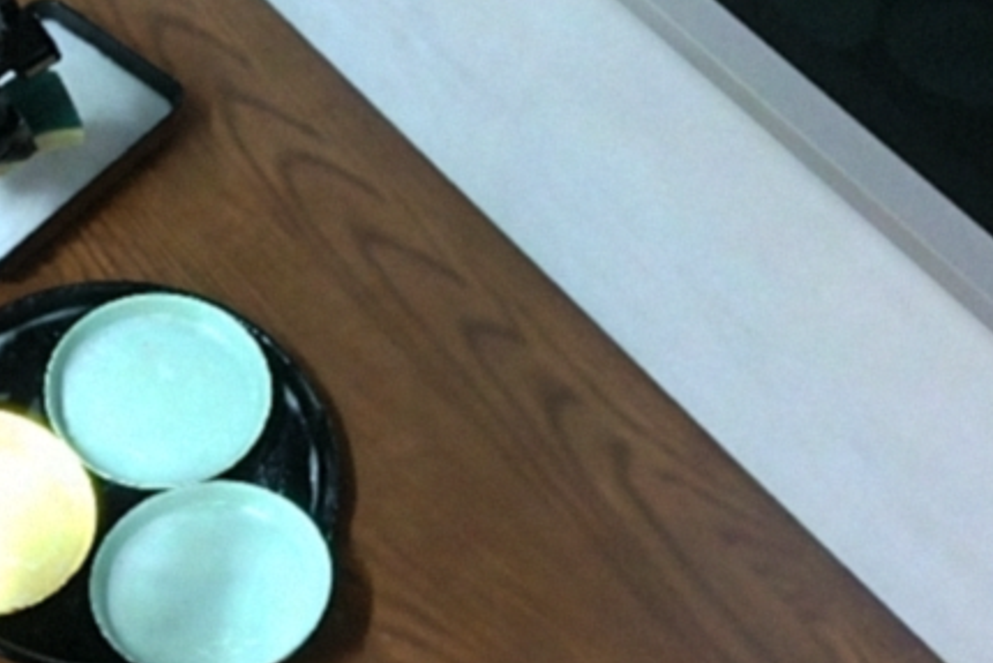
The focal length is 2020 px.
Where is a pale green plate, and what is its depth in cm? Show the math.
Location: (257, 562)
Endpoints: (90, 583), (330, 583)
Size in pixels = 330 - 90 = 240 px
Actual size: about 18.5 cm
Distance = focal length * actual size / size in pixels = 2020 * 18.5 / 240 = 155.7 cm
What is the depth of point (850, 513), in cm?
160.5
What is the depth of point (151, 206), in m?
1.800
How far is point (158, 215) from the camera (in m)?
1.795
